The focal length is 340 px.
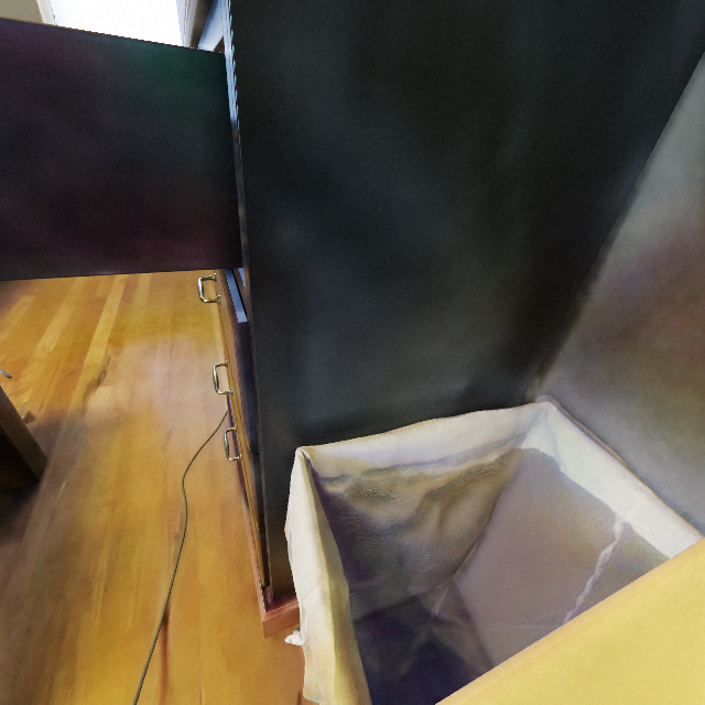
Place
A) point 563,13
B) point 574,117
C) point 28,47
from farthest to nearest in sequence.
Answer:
point 574,117
point 563,13
point 28,47

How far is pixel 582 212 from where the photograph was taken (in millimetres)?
393

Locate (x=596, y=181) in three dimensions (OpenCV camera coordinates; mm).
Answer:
(273, -191, 375)

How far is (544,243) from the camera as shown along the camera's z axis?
39.9cm

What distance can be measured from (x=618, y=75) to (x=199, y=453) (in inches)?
46.40

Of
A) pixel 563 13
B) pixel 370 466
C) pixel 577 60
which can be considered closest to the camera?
pixel 563 13

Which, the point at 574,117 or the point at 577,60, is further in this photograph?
the point at 574,117

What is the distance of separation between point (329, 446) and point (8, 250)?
1.195ft

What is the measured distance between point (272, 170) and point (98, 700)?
3.035ft

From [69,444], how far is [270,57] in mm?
1239

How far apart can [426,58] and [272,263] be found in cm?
18.9

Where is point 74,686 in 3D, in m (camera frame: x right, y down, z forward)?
(-0.507, 0.609, 0.612)

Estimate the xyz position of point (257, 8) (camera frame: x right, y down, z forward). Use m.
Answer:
(-0.056, -0.202, 0.197)

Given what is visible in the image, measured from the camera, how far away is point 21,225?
0.243 metres

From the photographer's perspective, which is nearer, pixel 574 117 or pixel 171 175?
pixel 171 175

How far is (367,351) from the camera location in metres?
0.386

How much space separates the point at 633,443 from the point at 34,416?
5.140 feet

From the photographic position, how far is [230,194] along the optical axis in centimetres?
28.2

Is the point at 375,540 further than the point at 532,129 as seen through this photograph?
Yes

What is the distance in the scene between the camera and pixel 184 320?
1.672m

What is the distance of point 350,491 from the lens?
1.570 ft

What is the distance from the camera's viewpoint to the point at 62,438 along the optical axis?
3.403 ft

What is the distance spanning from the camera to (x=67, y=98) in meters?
0.217
